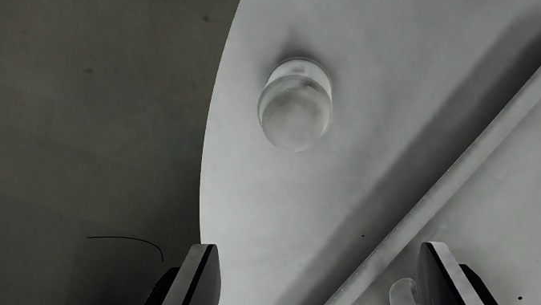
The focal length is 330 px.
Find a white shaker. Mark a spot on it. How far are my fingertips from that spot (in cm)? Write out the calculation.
Where the fingertips would meet: at (318, 247), depth: about 11.4 cm
White shaker: at (299, 119), depth: about 15.0 cm
Ahead = object depth - fingertip depth = 15.0 - 11.4 = 3.6 cm
Right of the fingertips: about -0.7 cm
Down from the fingertips: about -4.4 cm
Distance = sqrt(ahead^2 + right^2 + down^2) = sqrt(3.6^2 + (-0.7)^2 + (-4.4)^2) = 5.7 cm
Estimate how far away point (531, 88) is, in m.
0.186
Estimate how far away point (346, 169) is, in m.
0.236
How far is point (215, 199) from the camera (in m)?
0.246
